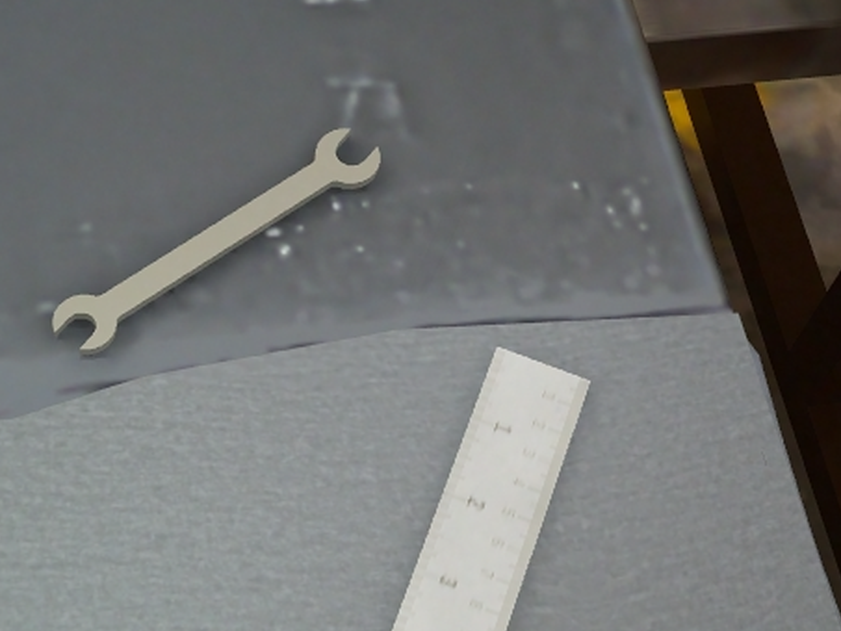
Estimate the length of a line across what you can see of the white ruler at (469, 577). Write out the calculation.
Actual size: about 3.0 cm
Edges: (418, 558), (517, 595)
Size in the image = sqrt((517 - 418)^2 + (595 - 558)^2) = 106 px
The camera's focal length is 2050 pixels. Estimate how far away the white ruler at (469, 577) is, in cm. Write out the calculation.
Depth = focal length * actual size / size in the image = 2050 * 3.0 / 106 = 58.0 cm
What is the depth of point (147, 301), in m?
0.59
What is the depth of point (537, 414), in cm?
60.1
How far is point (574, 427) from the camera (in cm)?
60.1
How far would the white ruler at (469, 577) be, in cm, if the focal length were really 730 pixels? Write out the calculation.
Depth = focal length * actual size / size in the image = 730 * 3.0 / 106 = 20.7 cm
